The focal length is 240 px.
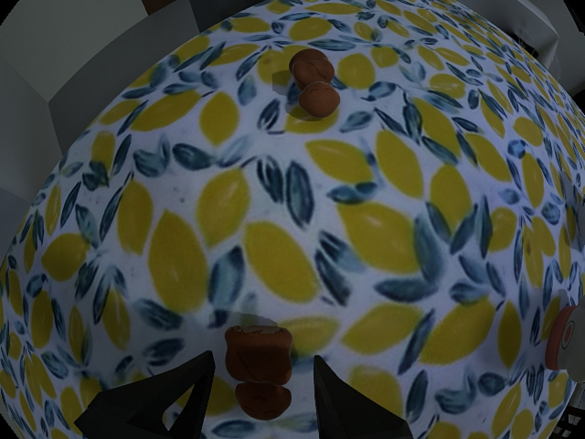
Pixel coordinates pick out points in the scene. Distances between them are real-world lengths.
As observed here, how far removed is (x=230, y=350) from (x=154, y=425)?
0.201 feet

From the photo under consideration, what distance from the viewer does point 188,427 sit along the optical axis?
79mm

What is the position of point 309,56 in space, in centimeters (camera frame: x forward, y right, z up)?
(16.6, 1.4, 13.4)

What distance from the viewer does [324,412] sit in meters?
0.091

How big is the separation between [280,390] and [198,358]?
5.0cm

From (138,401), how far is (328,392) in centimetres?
6.8

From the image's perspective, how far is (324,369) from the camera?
3.82 inches

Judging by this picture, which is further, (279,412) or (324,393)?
(279,412)

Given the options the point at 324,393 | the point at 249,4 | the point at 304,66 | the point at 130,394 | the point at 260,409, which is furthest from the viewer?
the point at 249,4

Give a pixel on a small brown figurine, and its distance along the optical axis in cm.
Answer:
[266, 376], 10.6 cm

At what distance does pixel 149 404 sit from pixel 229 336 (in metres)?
0.061

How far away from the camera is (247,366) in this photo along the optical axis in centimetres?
10.7

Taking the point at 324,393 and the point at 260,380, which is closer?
the point at 324,393

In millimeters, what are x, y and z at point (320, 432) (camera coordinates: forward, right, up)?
(83, 13, -101)

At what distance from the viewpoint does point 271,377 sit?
10.6cm

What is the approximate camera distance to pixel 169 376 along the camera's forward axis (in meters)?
0.077

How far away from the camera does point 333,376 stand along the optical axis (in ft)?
0.290

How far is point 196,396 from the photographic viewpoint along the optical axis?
0.311ft
